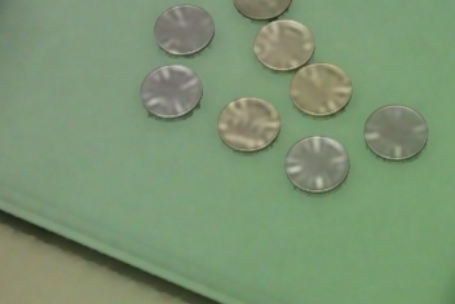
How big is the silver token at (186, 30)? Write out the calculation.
Actual span ~ 2.4 cm
Edges: (154, 30), (214, 30)
Apparent span = 214 - 154 = 60 px
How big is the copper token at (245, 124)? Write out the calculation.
Actual span ~ 2.4 cm
Edges: (217, 124), (280, 124)
Apparent span = 280 - 217 = 63 px
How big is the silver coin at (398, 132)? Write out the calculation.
Actual span ~ 2.4 cm
Edges: (363, 132), (427, 132)
Apparent span = 427 - 363 = 64 px
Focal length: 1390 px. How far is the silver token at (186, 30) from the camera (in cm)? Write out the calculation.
Depth = focal length * actual span / apparent span = 1390 * 2.4 / 60 = 55.6 cm
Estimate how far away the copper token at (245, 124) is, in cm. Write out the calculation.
Depth = focal length * actual span / apparent span = 1390 * 2.4 / 63 = 53.0 cm
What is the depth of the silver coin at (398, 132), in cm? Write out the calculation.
Depth = focal length * actual span / apparent span = 1390 * 2.4 / 64 = 52.1 cm
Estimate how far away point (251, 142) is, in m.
0.52
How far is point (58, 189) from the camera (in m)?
0.51
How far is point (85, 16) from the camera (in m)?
0.55
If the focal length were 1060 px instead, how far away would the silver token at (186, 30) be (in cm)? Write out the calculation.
Depth = focal length * actual span / apparent span = 1060 * 2.4 / 60 = 42.4 cm
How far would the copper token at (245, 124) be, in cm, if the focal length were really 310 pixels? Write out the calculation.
Depth = focal length * actual span / apparent span = 310 * 2.4 / 63 = 11.8 cm
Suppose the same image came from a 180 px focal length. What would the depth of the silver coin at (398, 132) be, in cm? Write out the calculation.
Depth = focal length * actual span / apparent span = 180 * 2.4 / 64 = 6.8 cm
